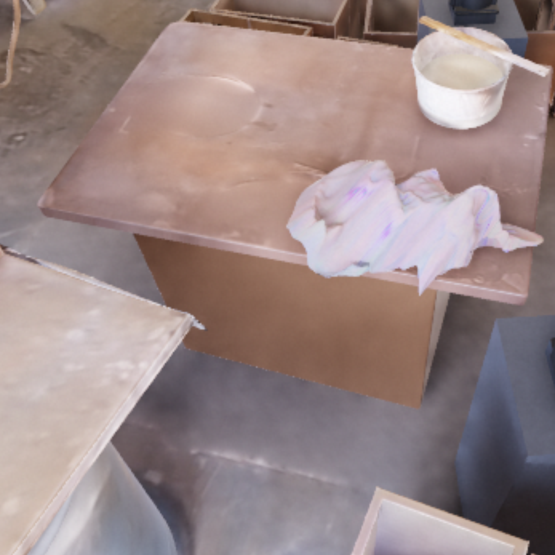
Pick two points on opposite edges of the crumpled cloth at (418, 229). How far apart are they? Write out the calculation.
Real size ≈ 23.0 cm
Edge pixels: (296, 205), (514, 249)
Size in the image = sqrt((514 - 296)^2 + (249 - 205)^2) = 222 px
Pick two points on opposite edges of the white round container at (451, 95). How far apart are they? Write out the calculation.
Real size ≈ 11.8 cm
Edge pixels: (412, 66), (500, 104)
Size in the image = sqrt((500 - 412)^2 + (104 - 66)^2) = 96 px
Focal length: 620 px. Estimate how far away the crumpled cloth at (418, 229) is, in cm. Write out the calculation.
Depth = focal length * real size / size in the image = 620 * 23.0 / 222 = 64.2 cm
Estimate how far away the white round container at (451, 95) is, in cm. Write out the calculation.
Depth = focal length * real size / size in the image = 620 * 11.8 / 96 = 76.2 cm
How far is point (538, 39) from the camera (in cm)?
123.3
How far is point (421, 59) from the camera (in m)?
0.782
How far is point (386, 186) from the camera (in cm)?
60.6
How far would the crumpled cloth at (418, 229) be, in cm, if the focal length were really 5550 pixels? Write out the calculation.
Depth = focal length * real size / size in the image = 5550 * 23.0 / 222 = 575.0 cm
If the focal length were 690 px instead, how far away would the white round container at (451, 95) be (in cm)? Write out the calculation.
Depth = focal length * real size / size in the image = 690 * 11.8 / 96 = 84.8 cm
